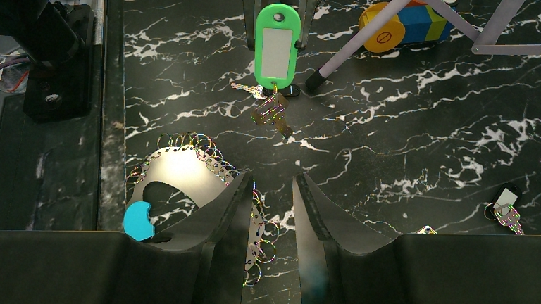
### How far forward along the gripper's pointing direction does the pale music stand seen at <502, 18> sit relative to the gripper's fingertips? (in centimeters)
25.1

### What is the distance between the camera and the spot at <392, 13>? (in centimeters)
33.2

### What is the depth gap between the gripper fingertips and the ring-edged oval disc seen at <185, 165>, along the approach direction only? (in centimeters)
13.2

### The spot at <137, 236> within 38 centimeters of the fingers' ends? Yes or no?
yes

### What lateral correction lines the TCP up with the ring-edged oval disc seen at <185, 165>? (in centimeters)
9.9 left

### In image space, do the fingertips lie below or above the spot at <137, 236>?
above

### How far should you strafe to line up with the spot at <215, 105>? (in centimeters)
7.3 left

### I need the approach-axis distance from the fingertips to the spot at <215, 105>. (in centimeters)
21.9

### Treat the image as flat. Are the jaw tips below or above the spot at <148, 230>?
above

